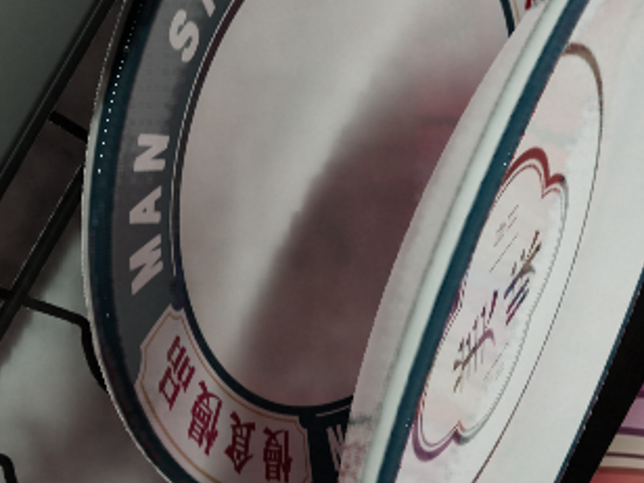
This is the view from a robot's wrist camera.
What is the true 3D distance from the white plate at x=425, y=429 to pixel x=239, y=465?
5.1 cm.
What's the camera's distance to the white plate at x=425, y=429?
13.7 cm.
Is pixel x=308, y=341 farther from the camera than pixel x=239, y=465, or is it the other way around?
Pixel x=308, y=341.
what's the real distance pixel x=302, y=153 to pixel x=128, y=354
7.0 cm.
